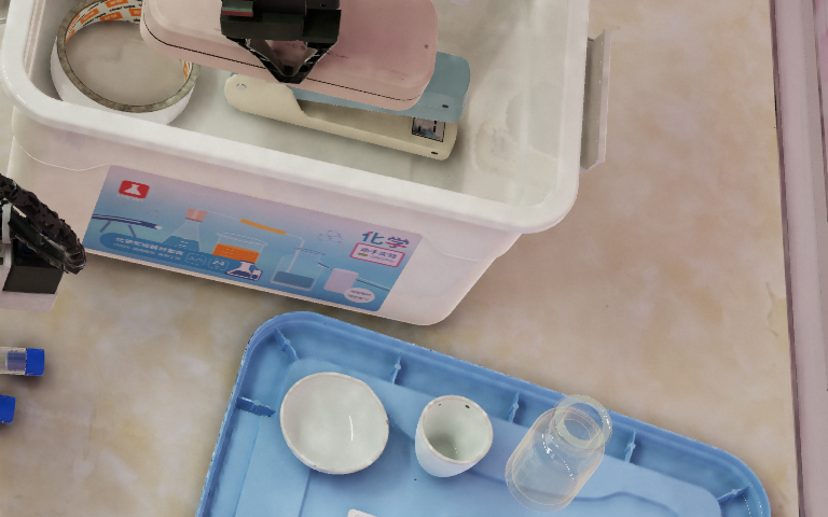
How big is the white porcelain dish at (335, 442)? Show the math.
Real size ≈ 6.5 cm
Edge pixels: (280, 422), (387, 422)
Size in pixels = 387 − 280 = 107 px
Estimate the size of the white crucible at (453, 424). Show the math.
Real size ≈ 4.6 cm
Edge pixels: (453, 395), (453, 474)
Size in pixels = 474 − 395 = 79 px
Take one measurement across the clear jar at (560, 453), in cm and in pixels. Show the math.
Real size ≈ 4.4 cm
Edge pixels: (529, 430), (590, 476)
Size in pixels = √((590 − 529)² + (476 − 430)²) = 76 px
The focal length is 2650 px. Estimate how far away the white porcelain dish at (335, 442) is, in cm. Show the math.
Depth = focal length × real size ÷ size in pixels = 2650 × 6.5 ÷ 107 = 161.0 cm
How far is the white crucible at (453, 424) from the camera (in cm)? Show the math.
Depth = focal length × real size ÷ size in pixels = 2650 × 4.6 ÷ 79 = 154.3 cm
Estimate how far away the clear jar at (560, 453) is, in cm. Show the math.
Depth = focal length × real size ÷ size in pixels = 2650 × 4.4 ÷ 76 = 153.4 cm
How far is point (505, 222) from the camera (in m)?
1.460
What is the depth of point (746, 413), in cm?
165.3
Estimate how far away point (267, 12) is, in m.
1.416
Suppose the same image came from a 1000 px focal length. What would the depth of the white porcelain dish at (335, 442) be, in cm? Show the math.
Depth = focal length × real size ÷ size in pixels = 1000 × 6.5 ÷ 107 = 60.7 cm
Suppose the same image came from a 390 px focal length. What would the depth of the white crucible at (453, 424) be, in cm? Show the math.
Depth = focal length × real size ÷ size in pixels = 390 × 4.6 ÷ 79 = 22.7 cm
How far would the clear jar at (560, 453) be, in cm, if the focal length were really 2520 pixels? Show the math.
Depth = focal length × real size ÷ size in pixels = 2520 × 4.4 ÷ 76 = 145.9 cm
